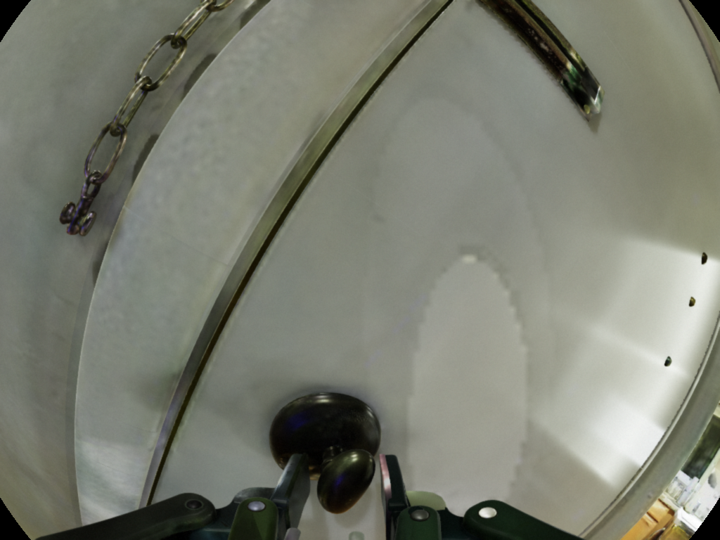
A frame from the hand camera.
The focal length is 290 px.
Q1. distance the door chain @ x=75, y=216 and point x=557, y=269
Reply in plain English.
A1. A straight line from the door chain @ x=75, y=216 to point x=557, y=269 would be 217 millimetres long.

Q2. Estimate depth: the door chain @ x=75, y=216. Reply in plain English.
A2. The camera depth at the door chain @ x=75, y=216 is 69 millimetres.

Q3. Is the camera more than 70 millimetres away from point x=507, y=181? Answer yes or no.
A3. yes

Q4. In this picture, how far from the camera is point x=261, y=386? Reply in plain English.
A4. From the lens, point x=261, y=386 is about 111 millimetres away.

